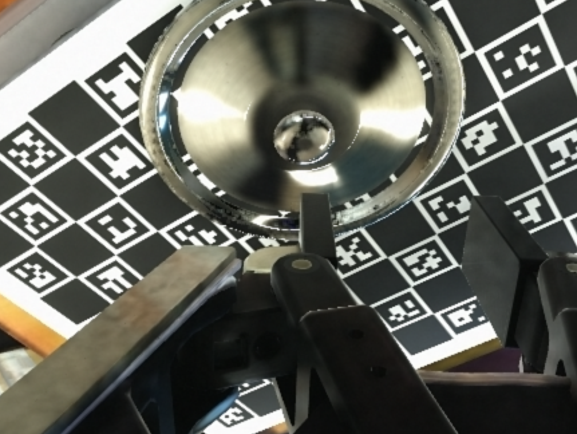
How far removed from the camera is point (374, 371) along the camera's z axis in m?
0.09

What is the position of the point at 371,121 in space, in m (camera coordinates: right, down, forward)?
(0.025, -0.029, 0.202)

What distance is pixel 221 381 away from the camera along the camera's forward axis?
12.1cm

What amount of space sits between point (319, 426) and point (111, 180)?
0.15 metres

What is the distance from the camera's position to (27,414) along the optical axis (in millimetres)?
79

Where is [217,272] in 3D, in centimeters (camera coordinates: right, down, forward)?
(-1.3, 1.0, 11.6)

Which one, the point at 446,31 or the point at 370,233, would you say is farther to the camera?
the point at 370,233

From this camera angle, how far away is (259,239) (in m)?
0.24

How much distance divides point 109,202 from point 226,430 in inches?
5.91

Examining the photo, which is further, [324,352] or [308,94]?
[308,94]

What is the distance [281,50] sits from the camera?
185mm

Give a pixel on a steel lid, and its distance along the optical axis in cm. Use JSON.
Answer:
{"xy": [352, 83], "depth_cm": 19.3}

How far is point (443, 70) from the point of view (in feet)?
0.63

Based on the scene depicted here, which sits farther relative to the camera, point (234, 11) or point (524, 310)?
point (234, 11)

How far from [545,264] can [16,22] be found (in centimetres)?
17.8

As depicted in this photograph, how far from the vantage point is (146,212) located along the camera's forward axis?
0.738ft

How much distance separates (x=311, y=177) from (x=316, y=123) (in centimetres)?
3.0

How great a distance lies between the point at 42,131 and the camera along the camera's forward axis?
0.20m
